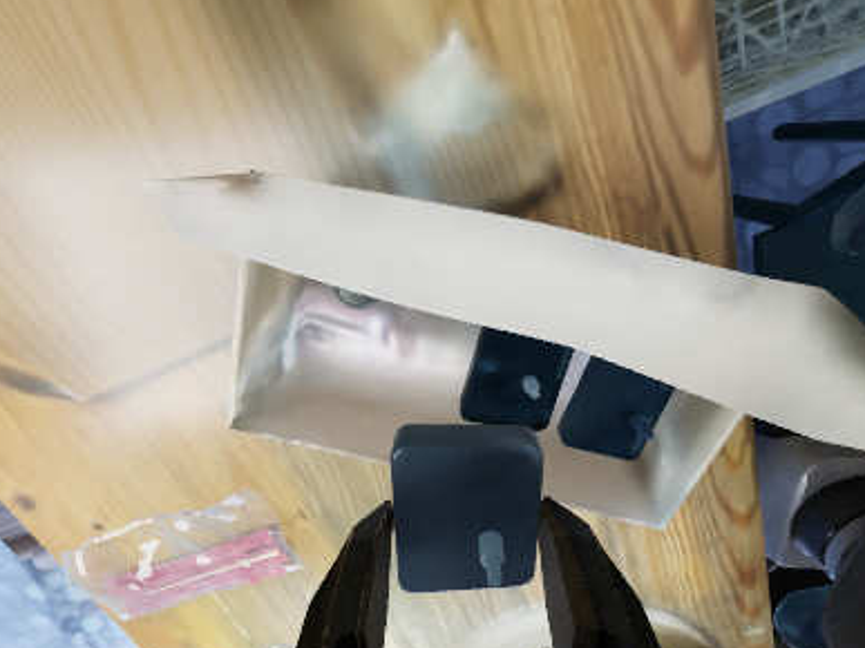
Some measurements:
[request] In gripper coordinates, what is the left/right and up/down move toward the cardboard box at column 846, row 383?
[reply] Right: 13.0 centimeters / up: 3.8 centimeters
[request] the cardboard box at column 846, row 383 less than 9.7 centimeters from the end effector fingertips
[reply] No
